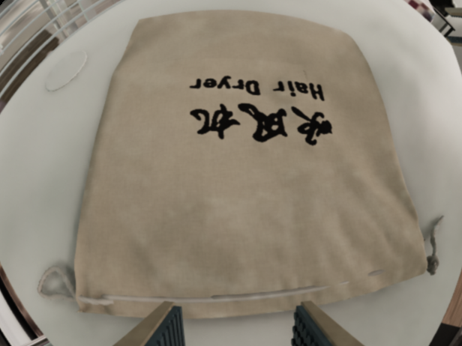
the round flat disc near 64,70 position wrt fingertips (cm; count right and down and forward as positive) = -19.3, -19.3, 5.7
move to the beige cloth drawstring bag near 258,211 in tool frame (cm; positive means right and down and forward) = 1.3, -4.5, 5.4
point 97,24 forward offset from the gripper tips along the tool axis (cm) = 6.7
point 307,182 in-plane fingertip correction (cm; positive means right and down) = 4.7, -6.4
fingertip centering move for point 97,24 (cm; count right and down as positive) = -18.8, -28.3
